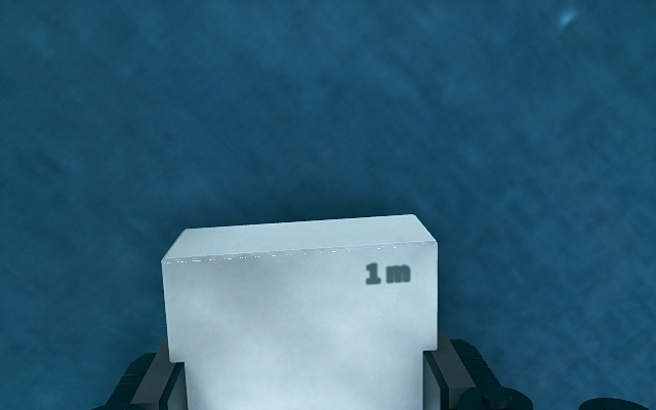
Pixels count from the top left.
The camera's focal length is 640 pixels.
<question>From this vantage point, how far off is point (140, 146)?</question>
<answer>17.1 centimeters</answer>
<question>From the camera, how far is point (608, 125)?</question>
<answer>17.5 centimeters</answer>
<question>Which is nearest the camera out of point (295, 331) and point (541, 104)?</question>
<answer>Point (295, 331)</answer>
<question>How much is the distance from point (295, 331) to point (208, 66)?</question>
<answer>7.6 centimeters</answer>
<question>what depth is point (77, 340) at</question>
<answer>18.3 centimeters</answer>
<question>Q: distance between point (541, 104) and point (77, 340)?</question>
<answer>14.4 centimeters</answer>
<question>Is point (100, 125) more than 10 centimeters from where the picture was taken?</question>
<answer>Yes</answer>
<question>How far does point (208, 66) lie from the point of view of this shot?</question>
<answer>16.7 centimeters</answer>
